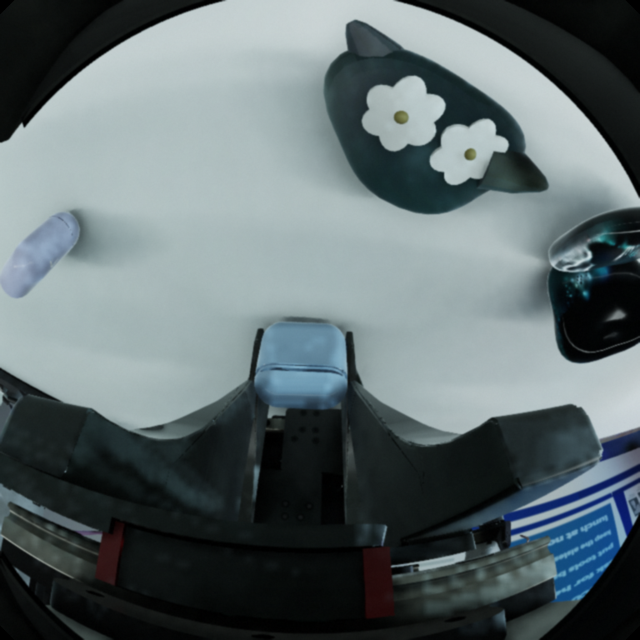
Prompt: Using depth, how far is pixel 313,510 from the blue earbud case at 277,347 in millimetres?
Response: Approximately 104 mm

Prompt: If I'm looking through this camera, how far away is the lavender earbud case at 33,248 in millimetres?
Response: Approximately 90 mm

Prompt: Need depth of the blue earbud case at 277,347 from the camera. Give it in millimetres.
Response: Approximately 147 mm

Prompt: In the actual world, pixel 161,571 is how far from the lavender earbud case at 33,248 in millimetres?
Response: Approximately 142 mm

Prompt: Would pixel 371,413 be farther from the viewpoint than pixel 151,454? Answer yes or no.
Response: Yes

